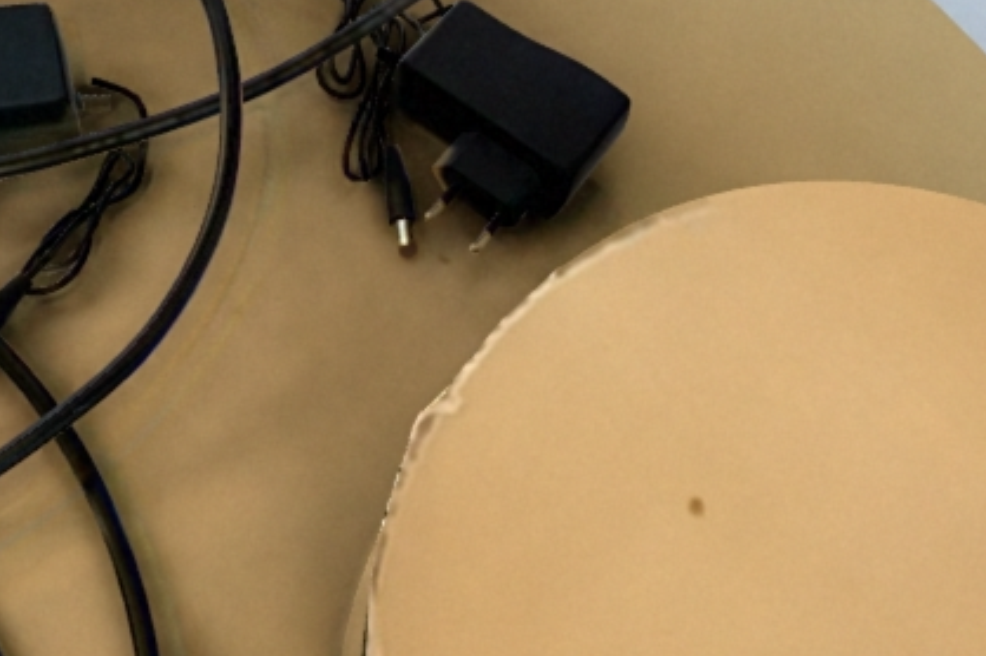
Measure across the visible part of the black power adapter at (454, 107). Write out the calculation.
Real span ≈ 8.9 cm
Edges: (377, 54), (576, 191)
Span in the image = sqrt((576 - 377)^2 + (191 - 54)^2) = 242 px
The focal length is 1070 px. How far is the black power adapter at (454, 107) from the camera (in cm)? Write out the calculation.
Distance = focal length * real span / span in the image = 1070 * 8.9 / 242 = 39.4 cm
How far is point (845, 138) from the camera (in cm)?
42.7
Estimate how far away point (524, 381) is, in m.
0.27
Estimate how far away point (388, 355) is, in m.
0.36
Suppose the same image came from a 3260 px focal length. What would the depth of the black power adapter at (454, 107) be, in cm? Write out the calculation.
Distance = focal length * real span / span in the image = 3260 * 8.9 / 242 = 119.9 cm
